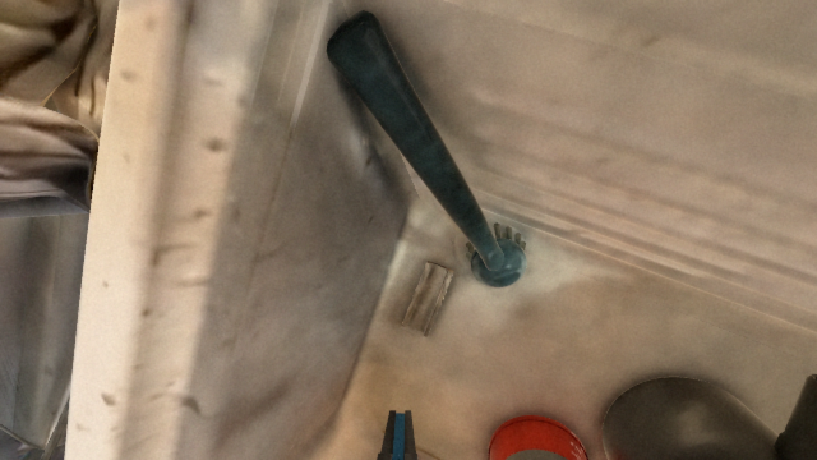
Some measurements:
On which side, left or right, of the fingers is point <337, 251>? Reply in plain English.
Relative to my fingers, point <337, 251> is on my left.
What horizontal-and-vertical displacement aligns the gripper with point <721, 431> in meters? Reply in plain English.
For the TCP to aim directly at point <721, 431>, the required in-plane correction is 0.240 meters to the right and 0.036 meters down.
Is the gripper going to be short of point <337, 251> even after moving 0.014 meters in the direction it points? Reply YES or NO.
YES.
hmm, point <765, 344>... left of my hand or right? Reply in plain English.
Measured against the claw, point <765, 344> lies right.
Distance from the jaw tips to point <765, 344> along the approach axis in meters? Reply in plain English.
Along the tool axis, point <765, 344> sits beyond the tool tip by 0.117 meters.
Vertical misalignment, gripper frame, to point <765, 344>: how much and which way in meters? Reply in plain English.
To bring the jaws onto point <765, 344> vertically in the wrist view, the gripper should travel 0.014 meters up.
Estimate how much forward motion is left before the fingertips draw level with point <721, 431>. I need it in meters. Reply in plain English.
Point <721, 431> lies ahead of the gripper tips, along the gripper axis, by 0.066 meters.
